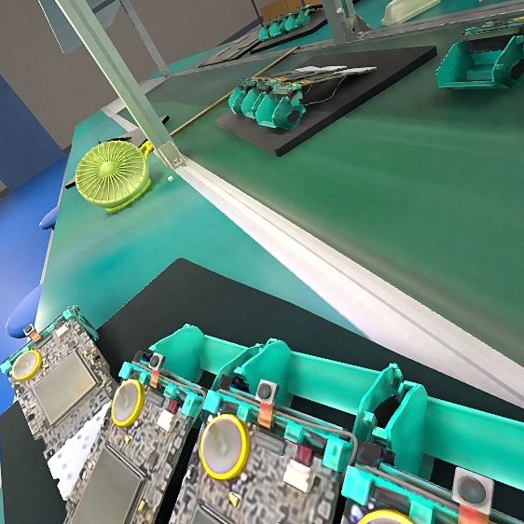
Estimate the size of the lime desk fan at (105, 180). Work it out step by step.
True size ≈ 13.8 cm
Edge pixels: (86, 200), (138, 148)
Size in pixels = sqrt((138 - 86)^2 + (200 - 148)^2) = 74 px
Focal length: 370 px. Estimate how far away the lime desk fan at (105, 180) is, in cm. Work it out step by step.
Distance = focal length * true size / size in pixels = 370 * 13.8 / 74 = 69.0 cm
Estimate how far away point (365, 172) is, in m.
0.368
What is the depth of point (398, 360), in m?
0.191
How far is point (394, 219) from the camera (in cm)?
29.4
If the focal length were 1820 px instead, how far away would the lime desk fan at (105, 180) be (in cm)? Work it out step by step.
Distance = focal length * true size / size in pixels = 1820 * 13.8 / 74 = 339.4 cm
